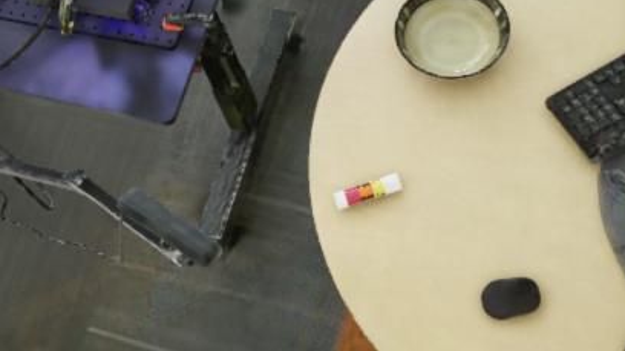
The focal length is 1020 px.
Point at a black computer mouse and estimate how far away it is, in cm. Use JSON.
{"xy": [517, 291], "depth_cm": 162.3}
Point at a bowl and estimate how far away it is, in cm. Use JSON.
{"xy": [478, 32], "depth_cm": 183.5}
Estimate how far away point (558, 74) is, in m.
1.79
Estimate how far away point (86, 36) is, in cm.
191.1
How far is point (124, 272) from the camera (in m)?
2.57
